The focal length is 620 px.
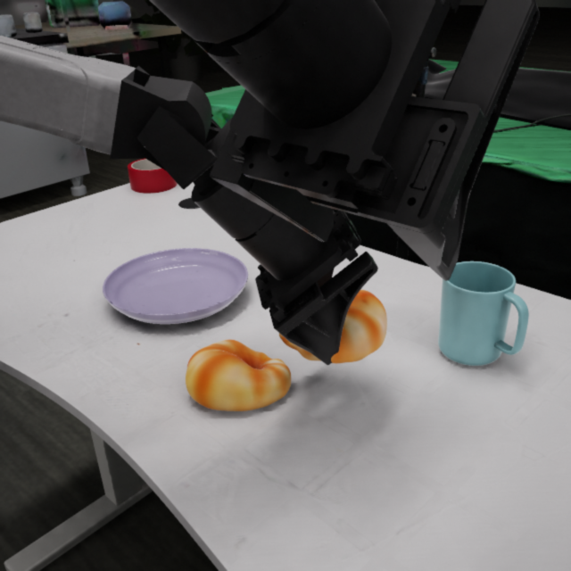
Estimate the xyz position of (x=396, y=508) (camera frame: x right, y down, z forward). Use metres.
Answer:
(0.094, 0.189, 0.520)

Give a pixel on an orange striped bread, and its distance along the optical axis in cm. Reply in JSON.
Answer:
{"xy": [238, 383], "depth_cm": 62.3}

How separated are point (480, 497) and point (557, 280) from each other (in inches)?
24.46

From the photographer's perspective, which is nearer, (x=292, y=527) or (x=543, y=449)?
(x=292, y=527)

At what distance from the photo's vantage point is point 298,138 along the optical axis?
0.24 meters

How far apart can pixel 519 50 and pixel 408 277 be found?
659 mm

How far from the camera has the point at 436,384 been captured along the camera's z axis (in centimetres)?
66.8

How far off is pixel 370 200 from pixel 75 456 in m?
1.53

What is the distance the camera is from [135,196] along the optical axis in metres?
1.23

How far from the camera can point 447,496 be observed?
0.53 meters

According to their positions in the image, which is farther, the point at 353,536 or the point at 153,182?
the point at 153,182

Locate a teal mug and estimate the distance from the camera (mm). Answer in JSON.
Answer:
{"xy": [475, 304], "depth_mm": 651}

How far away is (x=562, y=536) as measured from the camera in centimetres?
49.1

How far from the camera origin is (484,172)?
3.446ft

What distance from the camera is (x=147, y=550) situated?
131.7cm

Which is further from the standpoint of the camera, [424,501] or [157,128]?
[424,501]

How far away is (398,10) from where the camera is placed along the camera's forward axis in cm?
23.5

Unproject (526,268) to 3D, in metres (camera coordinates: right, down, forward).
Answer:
(0.419, -0.030, 1.070)

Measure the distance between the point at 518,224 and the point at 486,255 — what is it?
0.09 metres

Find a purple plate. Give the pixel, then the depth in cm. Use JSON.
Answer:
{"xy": [206, 288], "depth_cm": 87.1}
